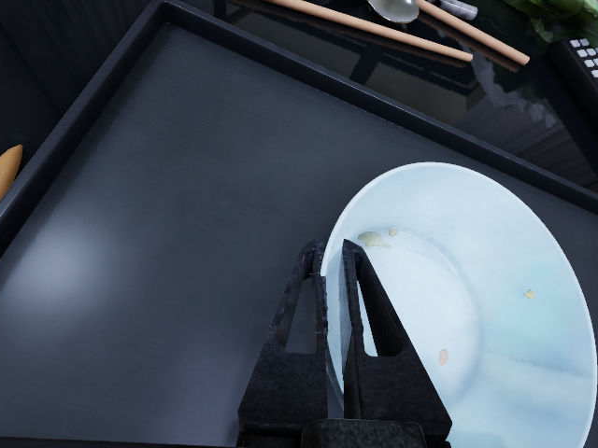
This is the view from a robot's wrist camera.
Query: Is the pointing axis of your fingers within 4.3 cm of the wooden chopstick @ x=317, y=10?
A) Yes B) No
Result: B)
Query: Along the approach direction, how far is the wooden chopstick @ x=317, y=10 past the fingertips?
A) 37.2 cm B) 17.2 cm C) 7.9 cm
Result: B)
